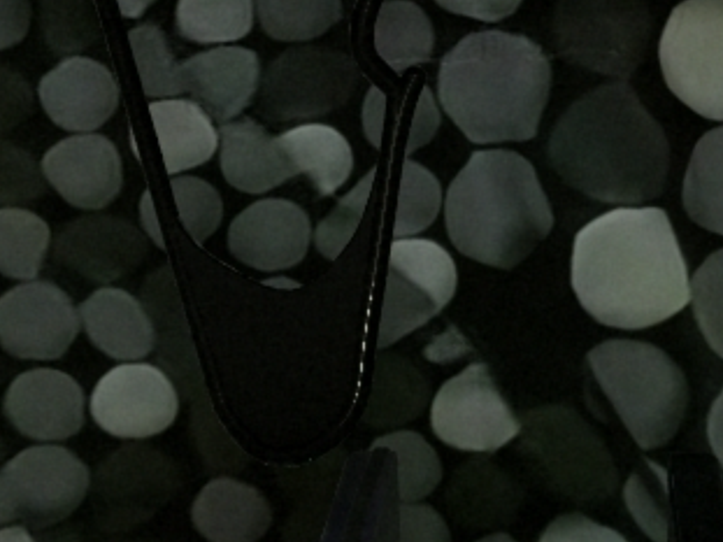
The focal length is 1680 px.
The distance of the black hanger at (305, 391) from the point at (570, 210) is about 6.8 inches.
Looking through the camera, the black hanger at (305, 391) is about 17.6 inches away.
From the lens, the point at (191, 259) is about 17.9 inches away.
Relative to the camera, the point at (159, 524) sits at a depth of 25.0 inches.
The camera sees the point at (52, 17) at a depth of 24.9 inches.
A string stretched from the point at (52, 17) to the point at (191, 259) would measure 8.3 inches.
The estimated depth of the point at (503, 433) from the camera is 23.7 inches.
